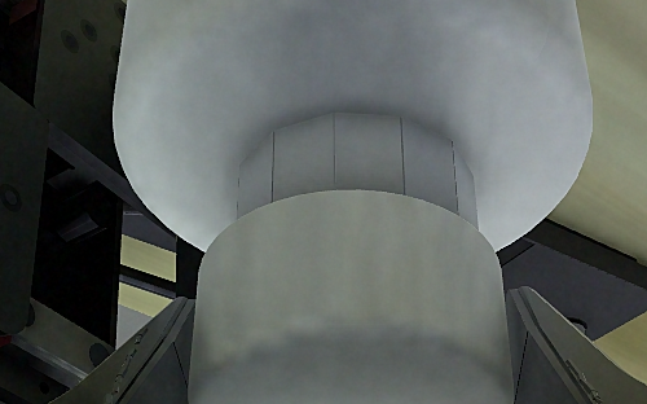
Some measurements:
The photo places the spot at pixel (271, 333) at a depth of 12 cm.
The photo places the spot at pixel (599, 317) at a depth of 42 cm.
The photo places the spot at pixel (478, 60) at a depth of 15 cm.
The photo places the spot at pixel (462, 365) at a depth of 13 cm.
The photo places the spot at pixel (387, 321) at a depth of 12 cm.
